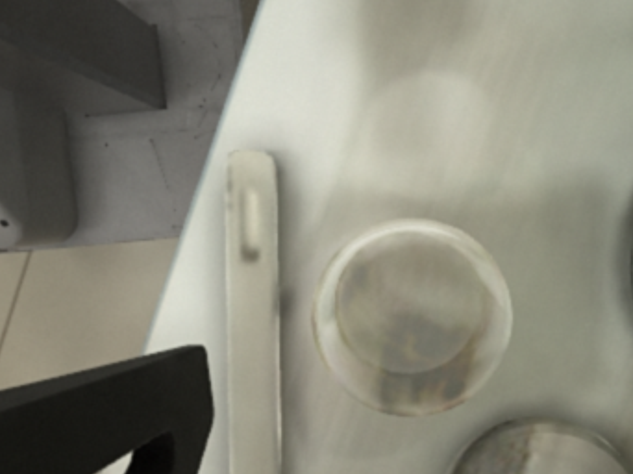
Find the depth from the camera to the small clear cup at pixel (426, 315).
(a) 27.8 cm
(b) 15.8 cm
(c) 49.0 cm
b

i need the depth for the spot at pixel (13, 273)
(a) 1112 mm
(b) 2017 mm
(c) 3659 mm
a

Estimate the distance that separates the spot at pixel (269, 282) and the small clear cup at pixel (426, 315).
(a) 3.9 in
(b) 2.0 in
b

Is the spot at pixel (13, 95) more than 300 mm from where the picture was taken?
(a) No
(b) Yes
b

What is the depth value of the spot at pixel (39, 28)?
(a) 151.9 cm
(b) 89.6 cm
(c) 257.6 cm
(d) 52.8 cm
d

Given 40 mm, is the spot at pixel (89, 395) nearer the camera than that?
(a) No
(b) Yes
a

